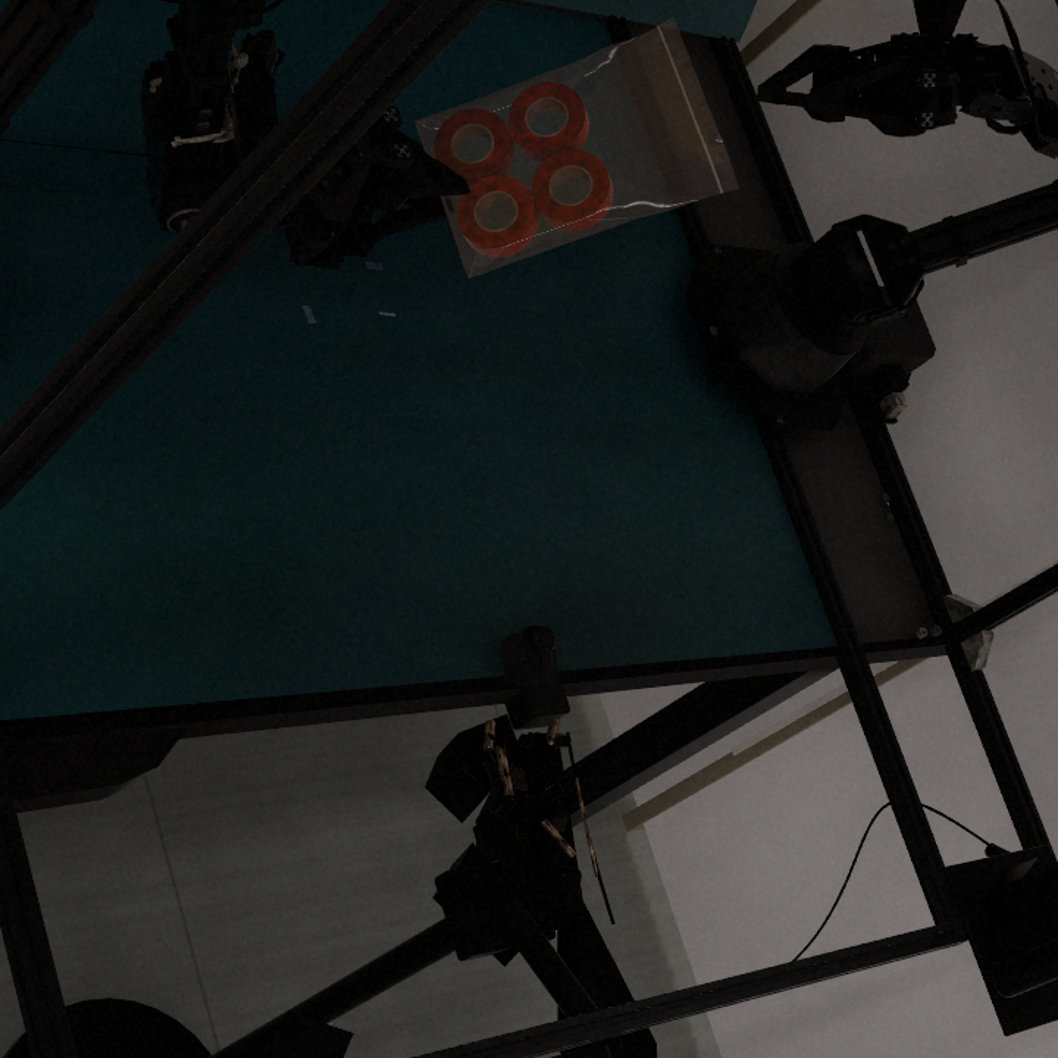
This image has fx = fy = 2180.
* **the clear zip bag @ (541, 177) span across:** 0.19 metres
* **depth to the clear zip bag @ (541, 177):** 1.64 metres
